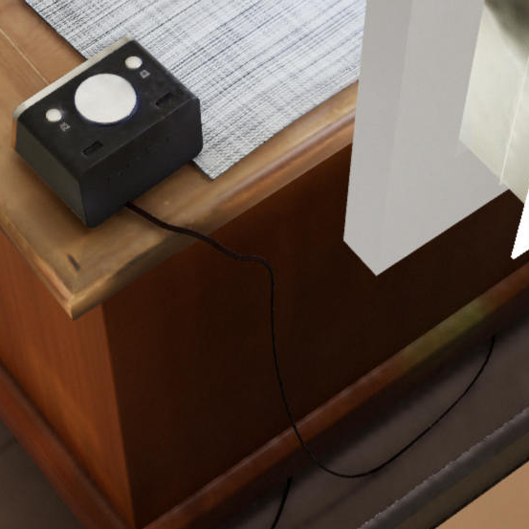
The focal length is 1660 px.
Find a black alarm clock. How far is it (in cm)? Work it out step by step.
Location: (71, 141)
Edges: (40, 177), (179, 80)
Span in pixels = √((179 − 40)² + (177 − 80)²) = 169 px
Actual span ≈ 11.1 cm
Depth = focal length × actual span / span in pixels = 1660 × 11.1 / 169 = 109.0 cm
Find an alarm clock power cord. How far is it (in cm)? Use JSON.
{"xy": [234, 254], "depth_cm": 110.8}
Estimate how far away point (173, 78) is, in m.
1.071
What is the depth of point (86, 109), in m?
1.054
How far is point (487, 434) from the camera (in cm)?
170.9
